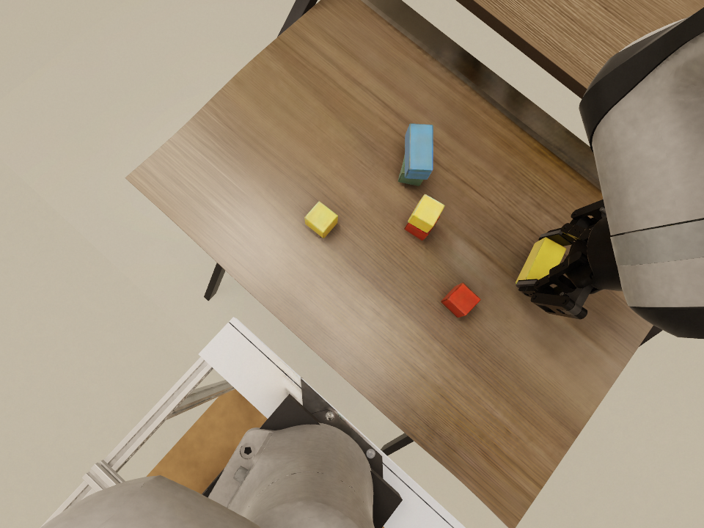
What's the range from the camera to the yellow cube at pixel (419,220)?
Answer: Somewhere near 506 mm.
Is the red cube at pixel (468,298) out past 400 mm from the camera?
Answer: yep
Of the spot at pixel (400,323) and the spot at pixel (603,232), which has the smaller depth?
Answer: The spot at pixel (603,232) is in front.
